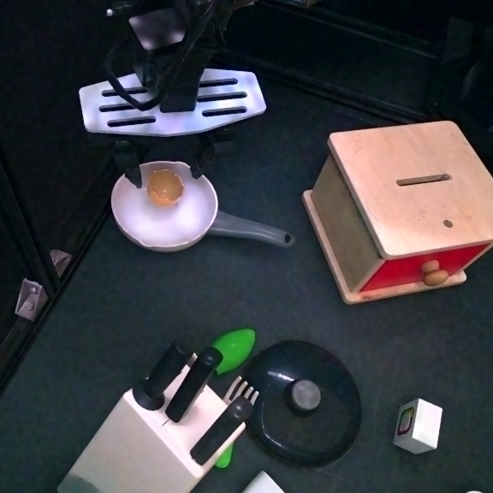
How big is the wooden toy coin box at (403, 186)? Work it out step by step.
True size ≈ 17.6 cm
Endpoints: (379, 127), (444, 287)
Size in the image = sqrt((444 - 379)^2 + (287 - 127)^2) = 173 px
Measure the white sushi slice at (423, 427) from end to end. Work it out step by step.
True size ≈ 4.0 cm
Endpoints: (397, 422), (439, 430)
Size in the image = sqrt((439 - 397)^2 + (430 - 422)^2) = 43 px
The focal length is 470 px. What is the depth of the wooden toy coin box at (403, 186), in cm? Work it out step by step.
Distance from the camera = focal length * true size / size in the image = 470 * 17.6 / 173 = 47.8 cm
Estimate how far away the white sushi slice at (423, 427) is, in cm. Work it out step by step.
Distance from the camera = focal length * true size / size in the image = 470 * 4.0 / 43 = 43.7 cm
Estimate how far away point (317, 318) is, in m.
0.493
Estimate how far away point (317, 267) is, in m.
0.525
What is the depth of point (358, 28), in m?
0.742
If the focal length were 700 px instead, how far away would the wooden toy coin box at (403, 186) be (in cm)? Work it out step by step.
Distance from the camera = focal length * true size / size in the image = 700 * 17.6 / 173 = 71.2 cm
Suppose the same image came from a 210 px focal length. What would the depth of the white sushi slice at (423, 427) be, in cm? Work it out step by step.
Distance from the camera = focal length * true size / size in the image = 210 * 4.0 / 43 = 19.5 cm
